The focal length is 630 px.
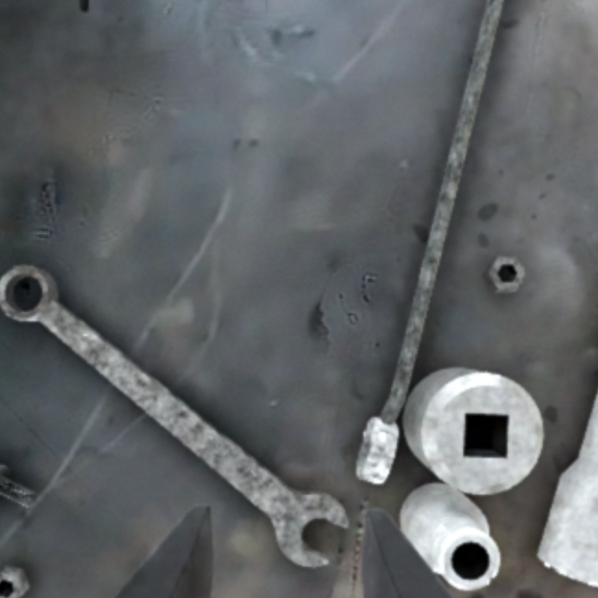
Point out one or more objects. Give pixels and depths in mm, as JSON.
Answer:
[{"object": "large silver socket", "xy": [504, 430], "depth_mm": 187}, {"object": "silver wrench", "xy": [222, 458], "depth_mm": 207}, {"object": "silver socket extension", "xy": [567, 538], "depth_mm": 196}]

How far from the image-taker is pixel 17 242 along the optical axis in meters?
0.22

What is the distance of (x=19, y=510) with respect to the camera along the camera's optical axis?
0.21 meters

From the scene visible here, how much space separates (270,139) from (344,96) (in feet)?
0.10

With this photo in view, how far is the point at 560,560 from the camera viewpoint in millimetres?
196

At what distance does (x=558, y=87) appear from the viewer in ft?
0.74

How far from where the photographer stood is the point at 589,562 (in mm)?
192

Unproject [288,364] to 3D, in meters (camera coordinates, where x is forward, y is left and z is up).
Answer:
(0.217, 0.004, -0.024)

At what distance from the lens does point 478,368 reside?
218mm

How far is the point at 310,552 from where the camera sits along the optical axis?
0.676 feet

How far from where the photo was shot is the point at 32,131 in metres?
0.22

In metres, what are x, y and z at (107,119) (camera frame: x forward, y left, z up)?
(0.221, 0.067, 0.062)

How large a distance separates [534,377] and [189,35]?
16.9 centimetres
